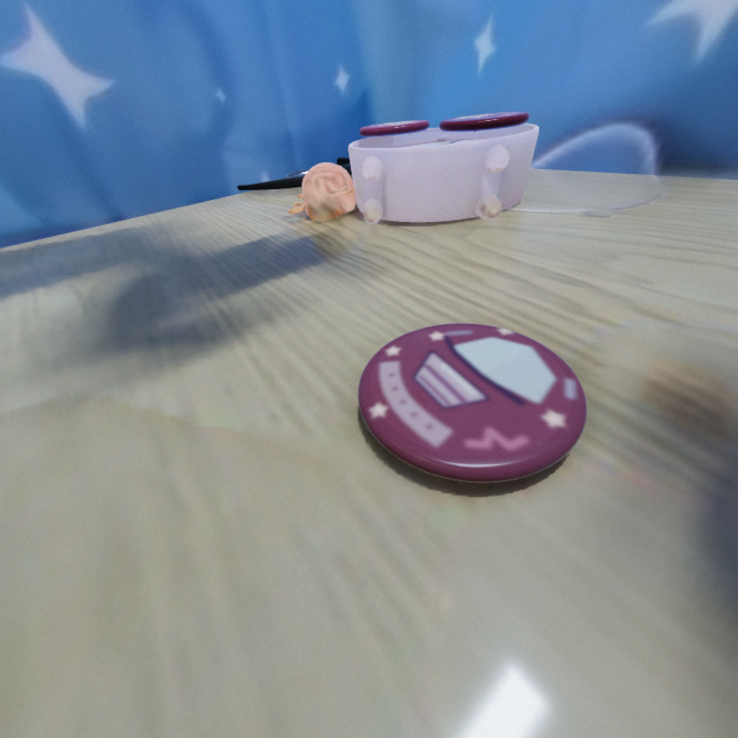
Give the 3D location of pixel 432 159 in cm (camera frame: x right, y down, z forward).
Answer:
(3.4, -11.2, 17.3)

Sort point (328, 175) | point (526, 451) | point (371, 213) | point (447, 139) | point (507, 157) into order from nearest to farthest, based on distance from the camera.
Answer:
point (526, 451) → point (507, 157) → point (371, 213) → point (328, 175) → point (447, 139)

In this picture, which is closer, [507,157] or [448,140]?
[507,157]

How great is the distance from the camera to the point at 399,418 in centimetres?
7.0

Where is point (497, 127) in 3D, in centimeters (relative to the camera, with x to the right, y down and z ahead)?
(7.1, -13.3, 17.9)

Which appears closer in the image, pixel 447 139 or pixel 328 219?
pixel 328 219

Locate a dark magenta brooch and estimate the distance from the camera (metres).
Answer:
[470,124], 0.180 metres

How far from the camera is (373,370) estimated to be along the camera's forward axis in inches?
3.27

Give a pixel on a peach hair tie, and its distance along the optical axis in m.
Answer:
(328,179), 0.214 m

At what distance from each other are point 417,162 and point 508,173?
0.05m

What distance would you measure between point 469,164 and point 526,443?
0.17 m

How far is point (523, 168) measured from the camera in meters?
0.19

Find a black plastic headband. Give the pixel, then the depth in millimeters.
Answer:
(259, 185), 330 millimeters

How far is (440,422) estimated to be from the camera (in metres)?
0.07

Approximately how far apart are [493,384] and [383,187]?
166 millimetres

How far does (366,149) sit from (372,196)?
0.03 meters

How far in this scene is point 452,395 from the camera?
0.07 metres

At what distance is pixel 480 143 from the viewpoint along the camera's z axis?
0.17 m

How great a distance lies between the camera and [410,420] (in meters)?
0.07

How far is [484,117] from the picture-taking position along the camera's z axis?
0.601 feet
